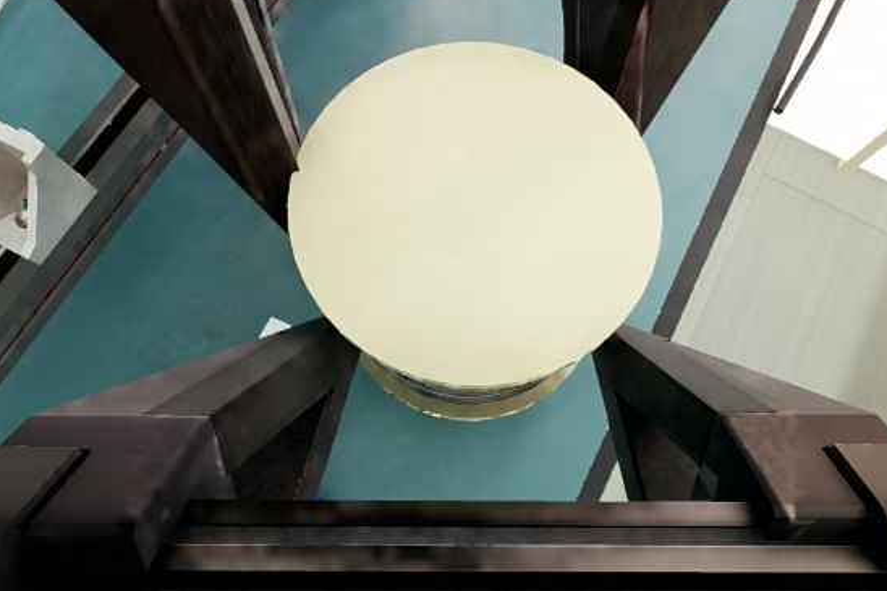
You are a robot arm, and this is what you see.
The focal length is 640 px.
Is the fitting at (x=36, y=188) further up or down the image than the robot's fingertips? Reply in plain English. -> The fitting at (x=36, y=188) is further up in the image.
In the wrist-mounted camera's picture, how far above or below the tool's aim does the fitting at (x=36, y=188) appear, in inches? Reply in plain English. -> Approximately 1.0 in up.
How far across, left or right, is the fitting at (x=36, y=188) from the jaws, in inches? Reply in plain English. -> About 4.7 in to the left, I think.
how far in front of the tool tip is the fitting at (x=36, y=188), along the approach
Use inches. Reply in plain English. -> Approx. 1.3 in.
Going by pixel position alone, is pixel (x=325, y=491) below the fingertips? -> Yes.
